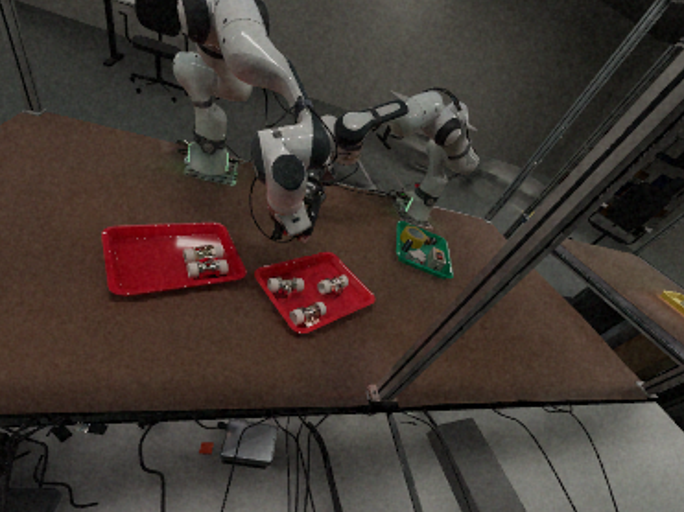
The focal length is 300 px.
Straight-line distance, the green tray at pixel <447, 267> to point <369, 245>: 359 mm.
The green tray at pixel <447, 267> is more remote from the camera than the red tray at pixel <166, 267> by 522 mm.
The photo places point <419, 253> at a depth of 1305 mm.
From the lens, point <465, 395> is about 845 mm away.
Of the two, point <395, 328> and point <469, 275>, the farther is point <469, 275>.
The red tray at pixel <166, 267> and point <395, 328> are 707 mm apart.
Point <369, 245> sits 1279 mm from the camera.
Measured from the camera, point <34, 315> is 587 mm away.
